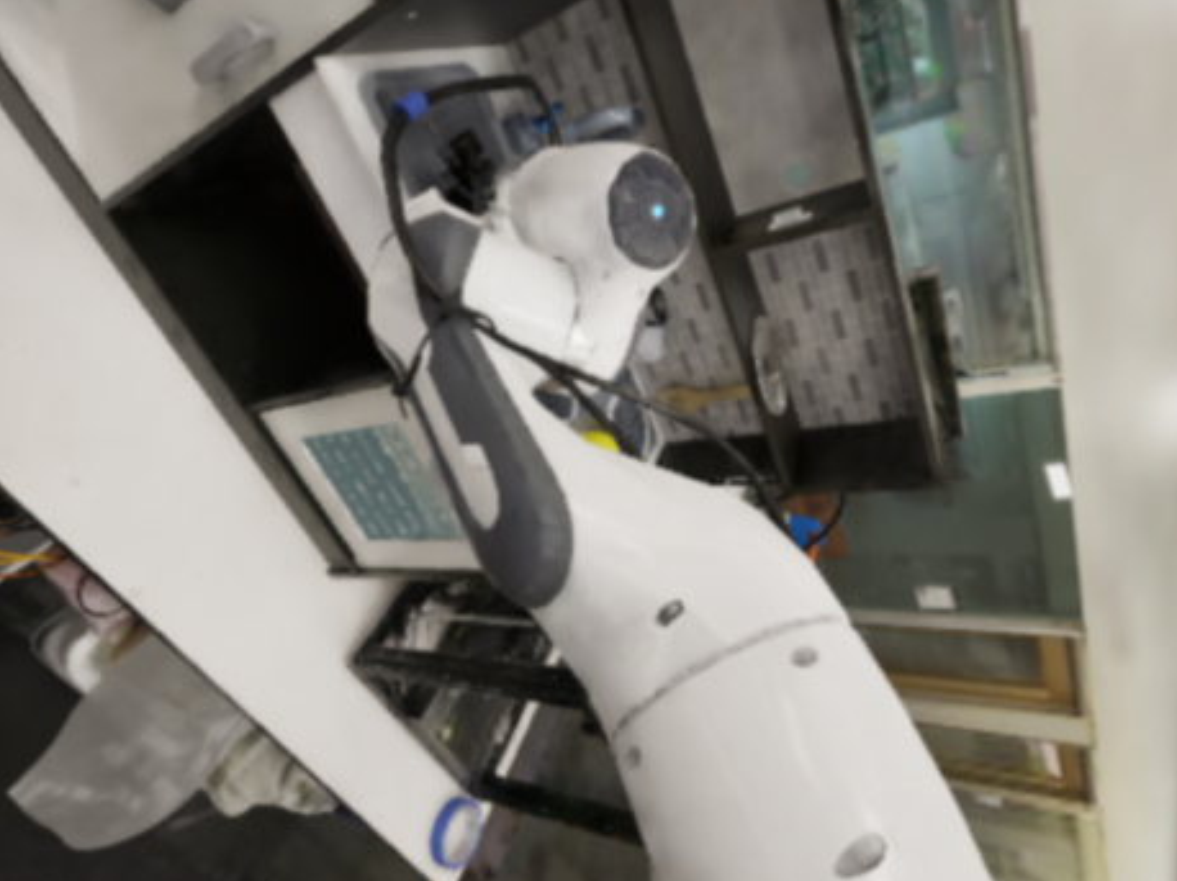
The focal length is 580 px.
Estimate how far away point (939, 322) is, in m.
0.99
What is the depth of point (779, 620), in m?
0.21
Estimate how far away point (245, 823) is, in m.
1.53
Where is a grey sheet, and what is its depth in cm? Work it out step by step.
Location: (165, 741)
Edges: (74, 709), (180, 806)
Span in pixels = sqrt((180 - 74)^2 + (806 - 709)^2) = 144 px
True span ≈ 20.2 cm
Distance = focal length * true span / span in pixels = 580 * 20.2 / 144 = 81.4 cm
